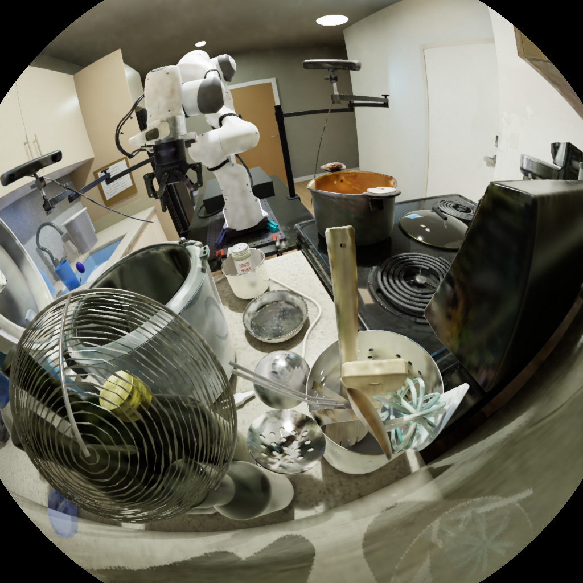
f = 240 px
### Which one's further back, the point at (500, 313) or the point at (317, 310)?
the point at (317, 310)

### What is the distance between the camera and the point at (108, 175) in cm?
63.5 cm

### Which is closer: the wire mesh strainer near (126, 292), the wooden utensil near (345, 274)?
the wire mesh strainer

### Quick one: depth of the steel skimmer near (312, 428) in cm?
15.7 cm

